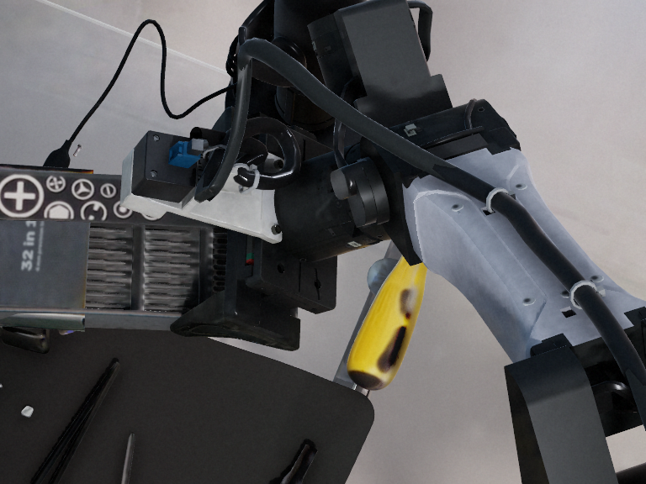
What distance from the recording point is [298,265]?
1.253 m

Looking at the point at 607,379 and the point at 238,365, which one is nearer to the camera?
the point at 607,379

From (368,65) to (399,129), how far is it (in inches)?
2.29

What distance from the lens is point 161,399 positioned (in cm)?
139.0

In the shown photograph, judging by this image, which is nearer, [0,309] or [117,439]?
[0,309]

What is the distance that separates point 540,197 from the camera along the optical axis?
1061mm

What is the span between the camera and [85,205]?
51.86 inches

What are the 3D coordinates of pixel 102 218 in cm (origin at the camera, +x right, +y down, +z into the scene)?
(-13.2, -1.4, 131.6)

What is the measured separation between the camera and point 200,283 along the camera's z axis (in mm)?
1308

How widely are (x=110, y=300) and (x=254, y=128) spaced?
0.510 feet

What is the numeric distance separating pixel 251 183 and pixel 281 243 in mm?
51

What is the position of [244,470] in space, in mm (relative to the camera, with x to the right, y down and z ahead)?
(-49, 143, 1376)

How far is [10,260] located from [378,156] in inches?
11.32

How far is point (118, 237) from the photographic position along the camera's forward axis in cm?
131.8

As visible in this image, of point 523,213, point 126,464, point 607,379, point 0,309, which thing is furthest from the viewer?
point 126,464

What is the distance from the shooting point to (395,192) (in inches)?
43.38

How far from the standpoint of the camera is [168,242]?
131.7 centimetres
